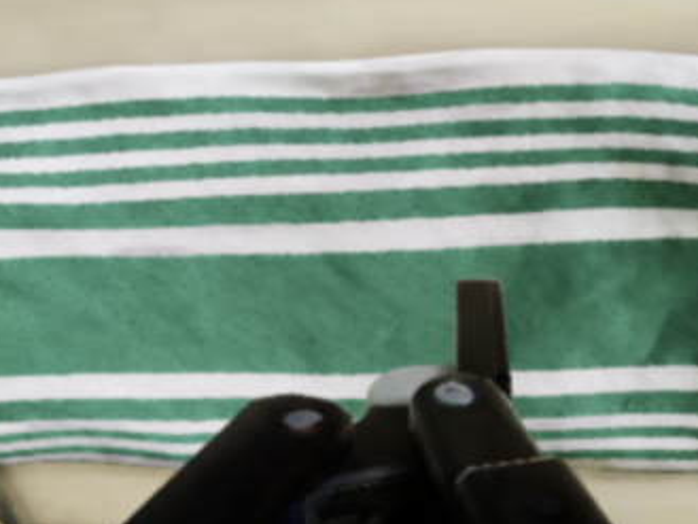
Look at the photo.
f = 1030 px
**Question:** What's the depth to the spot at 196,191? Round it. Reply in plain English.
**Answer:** It's 36 centimeters away.

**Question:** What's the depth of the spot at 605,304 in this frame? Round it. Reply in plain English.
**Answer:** Roughly 36 centimeters from the viewpoint.

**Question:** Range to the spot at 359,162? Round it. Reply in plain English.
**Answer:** 34 centimeters or so.

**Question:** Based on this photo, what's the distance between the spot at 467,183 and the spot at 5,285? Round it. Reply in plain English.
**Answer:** Estimated: 18 centimeters.

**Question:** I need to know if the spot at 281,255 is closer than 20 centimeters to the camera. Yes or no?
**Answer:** No

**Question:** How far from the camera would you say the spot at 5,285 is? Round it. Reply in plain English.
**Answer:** It's roughly 39 centimeters from the lens.

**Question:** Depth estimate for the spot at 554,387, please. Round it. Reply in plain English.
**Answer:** 38 centimeters or so.

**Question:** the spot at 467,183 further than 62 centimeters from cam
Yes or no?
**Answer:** No

